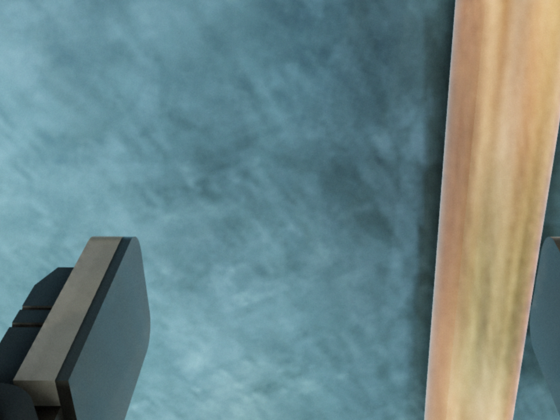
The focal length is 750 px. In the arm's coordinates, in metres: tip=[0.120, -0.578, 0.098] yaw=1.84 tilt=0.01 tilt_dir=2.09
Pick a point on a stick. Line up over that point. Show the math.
Stick: at (511, 156)
Spot straight below the gripper: (331, 129)
Offset right in the picture ≈ 0.038 m
Offset up in the picture ≈ 0.004 m
Picture right, in the arm's axes = (cos(yaw), sin(yaw)) = (cos(1.84), sin(1.84)) = (-0.266, 0.964)
Picture up, in the arm's axes = (-sin(yaw), cos(yaw)) = (-0.964, -0.266)
Move = offset right · picture right + offset up · picture up = 0.038 · (-0.266, 0.964) + 0.004 · (-0.964, -0.266) = (-0.014, 0.036) m
New position = tip + move = (0.120, -0.578) + (-0.014, 0.036) = (0.106, -0.542) m
Length of the move = √((-0.014)² + 0.036²) = 0.039 m
Lined up before moving (within 0.02 m)? 0.039 ≥ 0.02, so no
